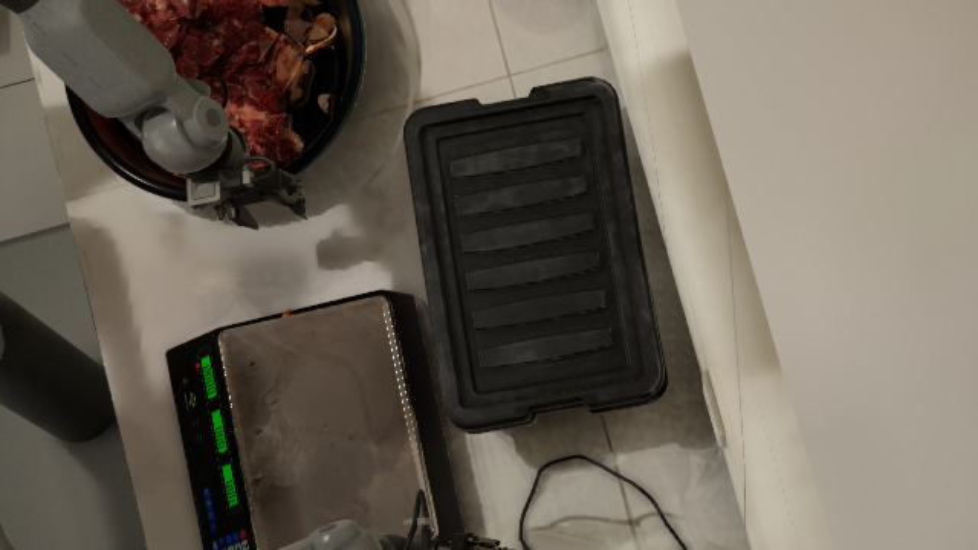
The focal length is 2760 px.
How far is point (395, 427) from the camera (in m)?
3.451
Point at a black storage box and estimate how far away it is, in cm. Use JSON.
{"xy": [595, 413], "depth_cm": 339.5}
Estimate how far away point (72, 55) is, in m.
3.101
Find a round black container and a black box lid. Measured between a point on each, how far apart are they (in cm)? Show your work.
Round black container: at (350, 38), depth ≈ 356.4 cm
Black box lid: at (491, 248), depth ≈ 344.0 cm
Offset in the image plane ≈ 32.6 cm
Depth offset = 356.4 - 344.0 = 12.4 cm
Total distance = sqrt(offset in the image plane^2 + depth offset^2) = sqrt(32.6^2 + 12.4^2) = 34.9 cm
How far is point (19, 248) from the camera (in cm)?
430.7
